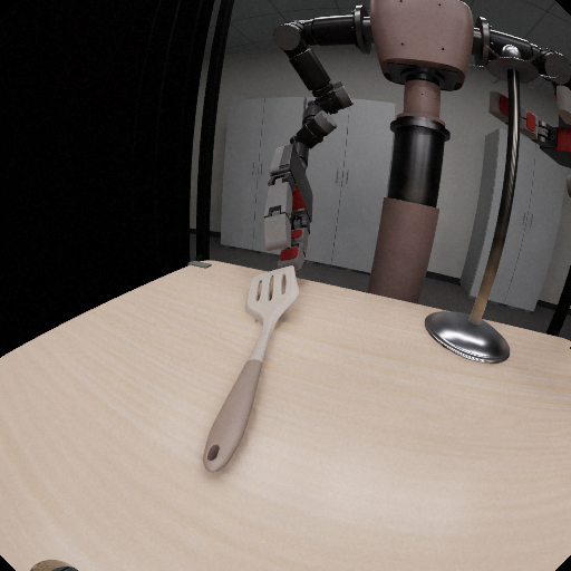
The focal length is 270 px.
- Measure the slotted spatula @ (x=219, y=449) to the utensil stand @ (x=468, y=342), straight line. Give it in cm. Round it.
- approx. 32 cm
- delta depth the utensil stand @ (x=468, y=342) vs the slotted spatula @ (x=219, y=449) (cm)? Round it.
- approx. 15 cm
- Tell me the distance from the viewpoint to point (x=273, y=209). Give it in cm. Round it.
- approx. 42 cm
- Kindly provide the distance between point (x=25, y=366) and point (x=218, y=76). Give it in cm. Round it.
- approx. 161 cm
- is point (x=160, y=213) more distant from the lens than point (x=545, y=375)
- yes
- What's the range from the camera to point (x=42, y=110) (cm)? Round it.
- approx. 59 cm
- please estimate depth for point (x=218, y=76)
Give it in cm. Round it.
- approx. 117 cm
